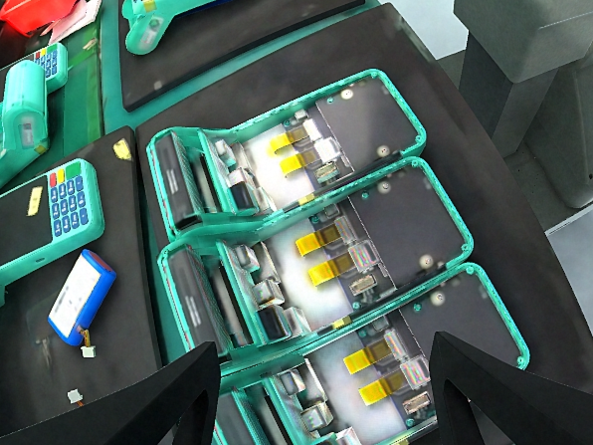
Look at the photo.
(1) Looking at this photo, what's the depth of the teal payment terminal at (x=317, y=145) in metres? Reply in plain English.
Solution: The distance from the camera to the teal payment terminal at (x=317, y=145) is 0.260 metres.
(2) How far away does the spot at (x=357, y=364) sit from the point where this was shot in metres? Reply in plain English.
Solution: The z-distance from the camera to the spot at (x=357, y=364) is 0.211 metres.
(3) does the spot at (x=253, y=413) exceed 0.089 metres in distance from the camera
Solution: Yes
